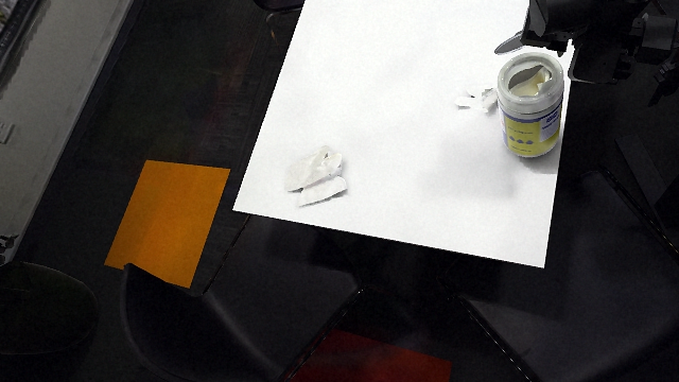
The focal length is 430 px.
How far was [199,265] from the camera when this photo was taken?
2.045 meters

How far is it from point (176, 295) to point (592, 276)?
1117 mm

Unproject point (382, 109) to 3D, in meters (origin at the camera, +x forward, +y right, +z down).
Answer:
(1.084, 0.107, -0.203)

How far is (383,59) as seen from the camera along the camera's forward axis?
3.733ft

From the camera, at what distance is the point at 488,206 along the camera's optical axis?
0.899m

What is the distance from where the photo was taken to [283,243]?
1.376 metres

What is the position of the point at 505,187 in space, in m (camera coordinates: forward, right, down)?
(0.900, 0.344, -0.008)

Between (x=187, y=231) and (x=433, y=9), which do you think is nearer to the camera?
(x=433, y=9)

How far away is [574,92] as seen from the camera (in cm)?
165.7

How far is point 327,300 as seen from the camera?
4.064 feet

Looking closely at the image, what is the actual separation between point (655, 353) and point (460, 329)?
67.1 centimetres

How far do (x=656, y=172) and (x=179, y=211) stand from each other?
6.611 feet

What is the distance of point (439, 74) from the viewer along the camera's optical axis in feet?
3.465

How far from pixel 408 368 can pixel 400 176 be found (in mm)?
853

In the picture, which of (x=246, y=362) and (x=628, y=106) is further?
(x=628, y=106)

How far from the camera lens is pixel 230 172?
218.0 centimetres

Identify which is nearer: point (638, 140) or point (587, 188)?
point (587, 188)
